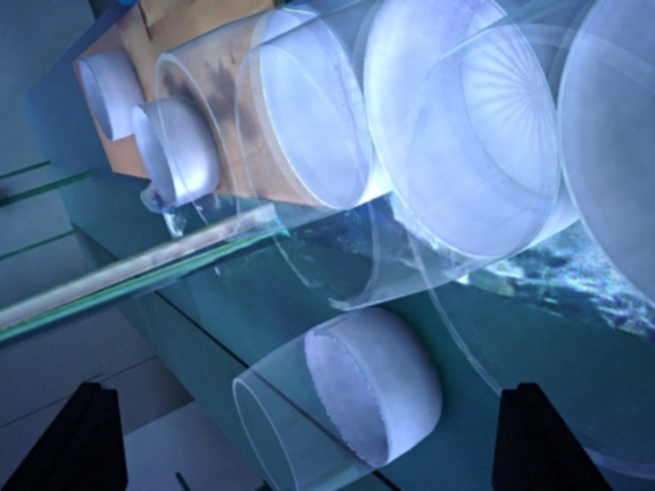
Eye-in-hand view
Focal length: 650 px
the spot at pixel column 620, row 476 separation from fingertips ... 44.5 centimeters.
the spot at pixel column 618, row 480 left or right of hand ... Right.
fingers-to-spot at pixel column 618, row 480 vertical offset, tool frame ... 25.5 centimeters down.
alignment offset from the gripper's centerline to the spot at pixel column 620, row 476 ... 22.7 centimeters right; 25.0 centimeters down.
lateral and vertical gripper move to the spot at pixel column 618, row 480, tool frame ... 22.7 centimeters right; 25.5 centimeters down.
